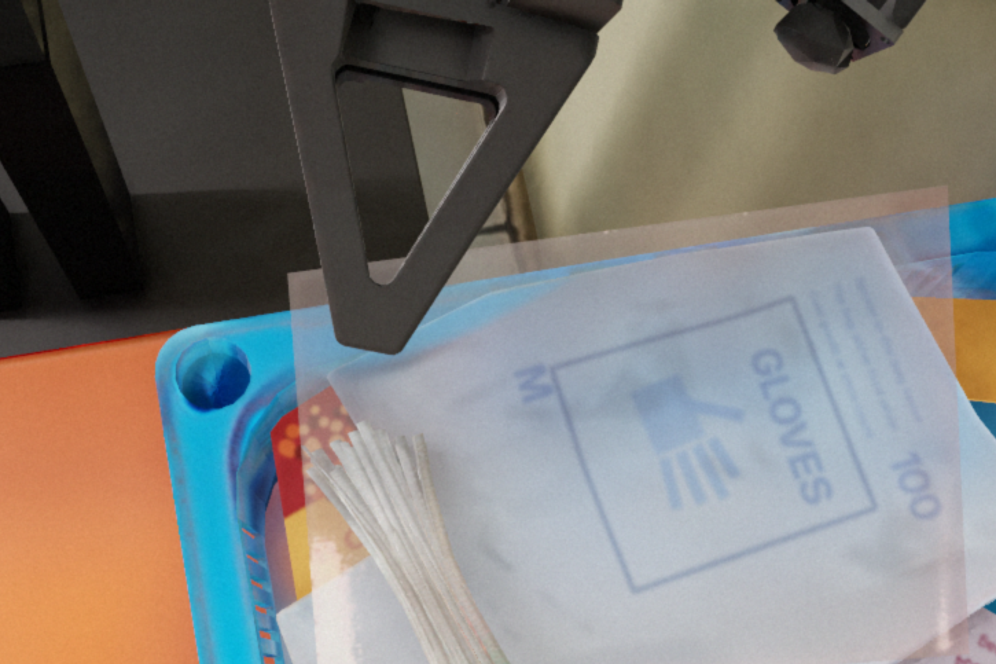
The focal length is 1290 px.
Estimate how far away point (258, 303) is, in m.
1.01
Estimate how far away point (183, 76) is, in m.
1.04
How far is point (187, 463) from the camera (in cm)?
37.2
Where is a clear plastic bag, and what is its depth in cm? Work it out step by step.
Pixel: (559, 407)
Edge pixels: (302, 471), (958, 419)
Span in the image = √((958 − 302)² + (471 − 419)²) = 658 px
Actual span ≈ 14.9 cm
Distance = focal length × actual span ÷ span in the image = 1290 × 14.9 ÷ 658 = 29.2 cm
